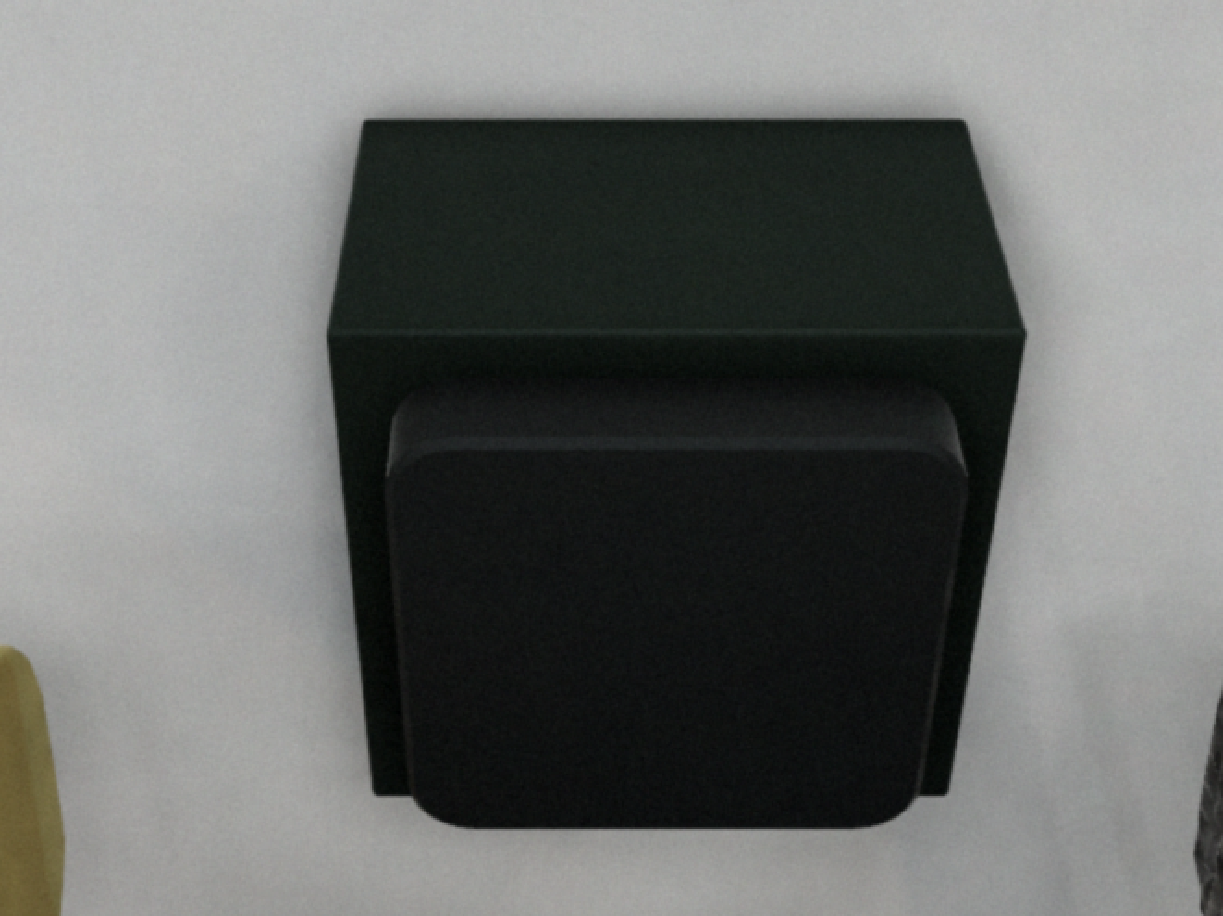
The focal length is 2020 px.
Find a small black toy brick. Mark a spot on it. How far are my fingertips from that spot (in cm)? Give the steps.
Where the fingertips would meet: pixel (636, 719), depth: about 9.9 cm
Small black toy brick: pixel (733, 354), depth: about 9.2 cm
Forward = object depth - fingertip depth = 9.2 - 9.9 = -0.7 cm
Right of the fingertips: about 0.4 cm
Down from the fingertips: about -1.8 cm
Distance = sqrt(forward^2 + right^2 + down^2) = sqrt((-0.7)^2 + 0.4^2 + (-1.8)^2) = 2.0 cm
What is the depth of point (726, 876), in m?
0.146
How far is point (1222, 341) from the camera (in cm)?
11.6
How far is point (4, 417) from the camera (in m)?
0.119
